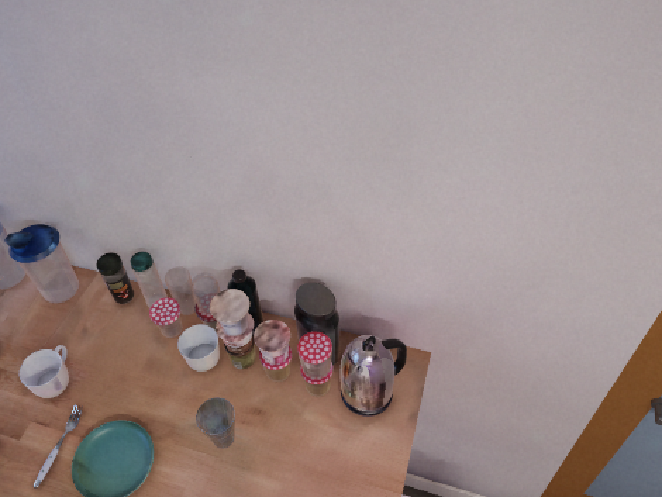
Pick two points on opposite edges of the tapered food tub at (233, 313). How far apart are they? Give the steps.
Actual span ≈ 11.0 cm
Edges: (229, 288), (229, 336)
Apparent span = 336 - 288 = 48 px
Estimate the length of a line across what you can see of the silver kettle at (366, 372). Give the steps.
Actual span ≈ 13.3 cm
Edges: (341, 363), (394, 383)
Apparent span = √((394 - 341)² + (383 - 363)²) = 57 px
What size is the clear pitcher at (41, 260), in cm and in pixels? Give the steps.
Actual span ≈ 23.6 cm
Edges: (27, 226), (58, 302)
Apparent span = √((58 - 27)² + (302 - 226)²) = 82 px
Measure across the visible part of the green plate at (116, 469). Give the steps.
Actual span ≈ 18.7 cm
Edges: (71, 461), (153, 461)
Apparent span = 153 - 71 = 82 px
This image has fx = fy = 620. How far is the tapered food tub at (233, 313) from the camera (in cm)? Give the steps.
Depth = focal length · actual span / apparent span = 620 · 11.0 / 48 = 142.1 cm
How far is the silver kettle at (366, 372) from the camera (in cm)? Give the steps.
Depth = focal length · actual span / apparent span = 620 · 13.3 / 57 = 144.7 cm
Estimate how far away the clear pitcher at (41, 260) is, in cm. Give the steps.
Depth = focal length · actual span / apparent span = 620 · 23.6 / 82 = 178.4 cm
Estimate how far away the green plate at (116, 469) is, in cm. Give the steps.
Depth = focal length · actual span / apparent span = 620 · 18.7 / 82 = 141.4 cm
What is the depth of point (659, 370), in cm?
137.9
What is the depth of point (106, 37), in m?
1.141
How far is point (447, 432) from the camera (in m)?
1.854
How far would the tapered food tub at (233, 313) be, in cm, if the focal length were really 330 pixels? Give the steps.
Depth = focal length · actual span / apparent span = 330 · 11.0 / 48 = 75.6 cm
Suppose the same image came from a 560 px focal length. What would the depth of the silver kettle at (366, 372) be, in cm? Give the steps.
Depth = focal length · actual span / apparent span = 560 · 13.3 / 57 = 130.7 cm
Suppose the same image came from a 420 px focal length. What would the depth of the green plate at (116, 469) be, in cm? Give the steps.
Depth = focal length · actual span / apparent span = 420 · 18.7 / 82 = 95.8 cm
